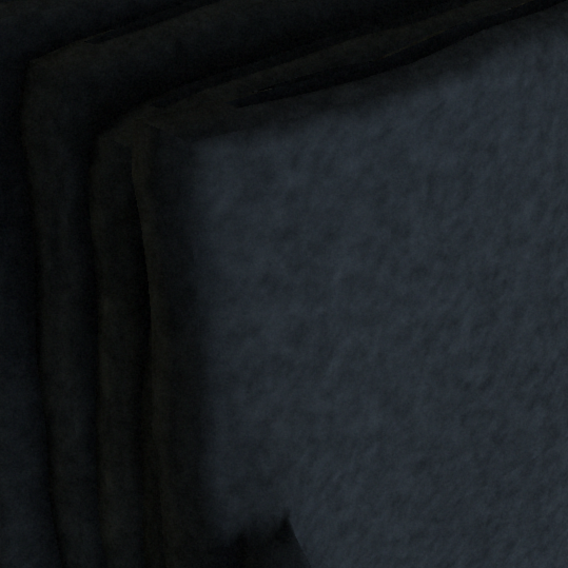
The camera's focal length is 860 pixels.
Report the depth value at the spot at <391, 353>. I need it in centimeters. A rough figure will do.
Roughly 12 centimeters
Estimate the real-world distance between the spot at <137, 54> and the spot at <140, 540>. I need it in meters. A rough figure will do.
Roughly 0.08 meters
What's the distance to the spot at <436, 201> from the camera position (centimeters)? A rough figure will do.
Roughly 12 centimeters
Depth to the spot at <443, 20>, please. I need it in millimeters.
Roughly 154 millimeters
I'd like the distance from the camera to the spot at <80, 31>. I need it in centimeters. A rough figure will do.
Roughly 13 centimeters
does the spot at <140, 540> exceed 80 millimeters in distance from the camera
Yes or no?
Yes
